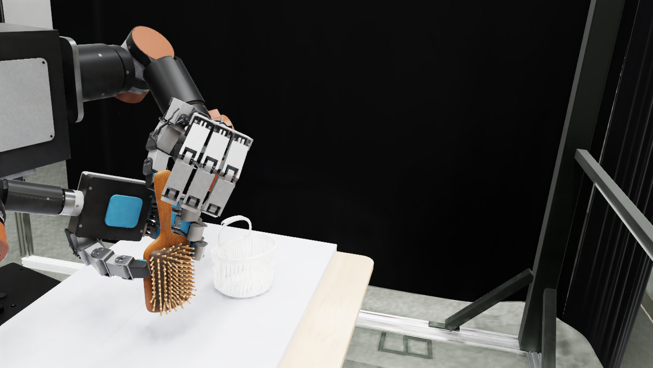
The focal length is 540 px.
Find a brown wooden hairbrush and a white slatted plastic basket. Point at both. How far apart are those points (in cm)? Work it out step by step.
Brown wooden hairbrush: at (161, 290), depth ≈ 88.4 cm
White slatted plastic basket: at (257, 286), depth ≈ 109.6 cm
Offset in the image plane ≈ 13.5 cm
Depth offset = 109.6 − 88.4 = 21.2 cm
Straight-line distance = √(offset in the image plane² + depth offset²) = √(13.5² + 21.2²) = 25.1 cm
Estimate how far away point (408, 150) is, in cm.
214.3
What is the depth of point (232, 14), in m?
2.142
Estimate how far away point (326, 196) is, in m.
2.293
